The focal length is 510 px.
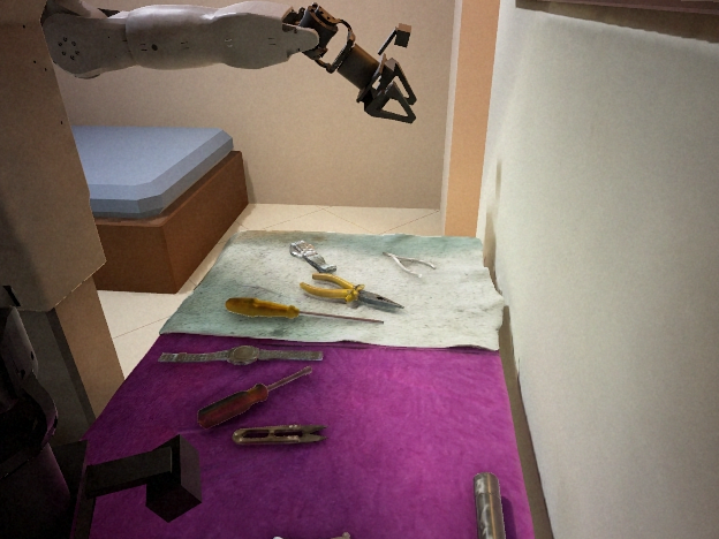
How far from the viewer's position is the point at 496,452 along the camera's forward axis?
49.4cm

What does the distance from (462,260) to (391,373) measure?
301 millimetres

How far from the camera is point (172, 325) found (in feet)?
2.234

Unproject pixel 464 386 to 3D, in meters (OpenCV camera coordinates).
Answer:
(0.120, 0.133, 0.577)

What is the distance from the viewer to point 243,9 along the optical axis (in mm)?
831

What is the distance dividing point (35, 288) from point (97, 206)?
1.419 m

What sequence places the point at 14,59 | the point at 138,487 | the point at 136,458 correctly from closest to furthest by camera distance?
1. the point at 136,458
2. the point at 138,487
3. the point at 14,59

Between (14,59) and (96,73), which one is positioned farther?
(96,73)

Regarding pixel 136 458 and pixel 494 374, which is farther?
pixel 494 374

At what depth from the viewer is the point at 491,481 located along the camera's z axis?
1.436 feet

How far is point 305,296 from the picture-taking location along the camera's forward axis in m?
0.743

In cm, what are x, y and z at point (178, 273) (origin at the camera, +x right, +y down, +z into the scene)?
(-77.8, 1.8, 216.6)

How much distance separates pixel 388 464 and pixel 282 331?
0.244m

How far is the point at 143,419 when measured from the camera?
53.8 cm

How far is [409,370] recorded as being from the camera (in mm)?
602

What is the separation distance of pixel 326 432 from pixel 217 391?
14.3 cm

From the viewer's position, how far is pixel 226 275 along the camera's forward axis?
31.43 inches
